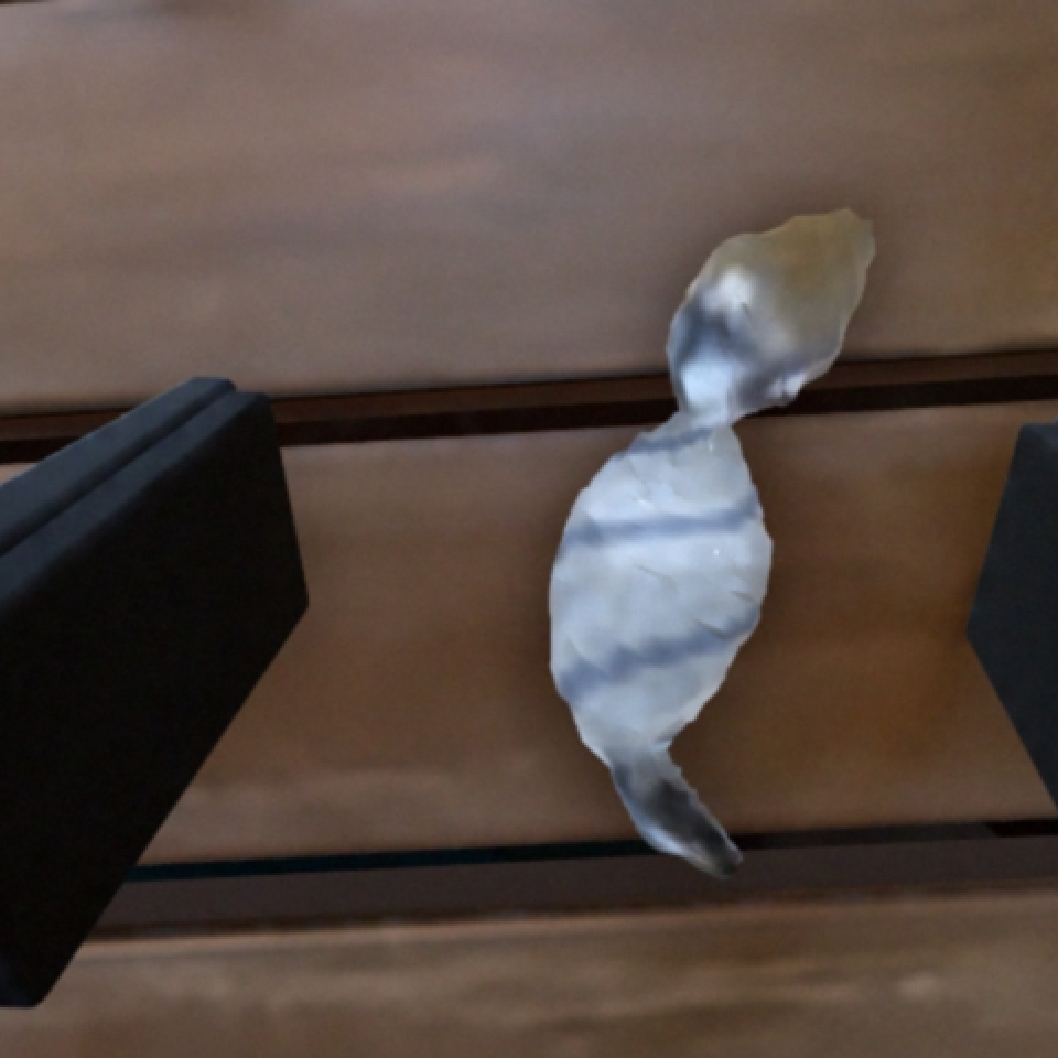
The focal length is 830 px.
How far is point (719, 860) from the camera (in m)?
0.098
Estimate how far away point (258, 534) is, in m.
0.070
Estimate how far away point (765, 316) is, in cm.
8.5
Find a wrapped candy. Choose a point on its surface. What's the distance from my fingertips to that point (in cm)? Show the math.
Where the fingertips would meet: at (639, 519), depth ≈ 7.6 cm
Wrapped candy: at (675, 510), depth ≈ 9.0 cm
Ahead = object depth - fingertip depth = 9.0 - 7.6 = 1.4 cm
Right of the fingertips ≈ 0.4 cm
Down from the fingertips ≈ -0.1 cm
Total distance = √(ahead² + right² + down²) = √(1.4² + 0.4² + (-0.1)²) = 1.5 cm
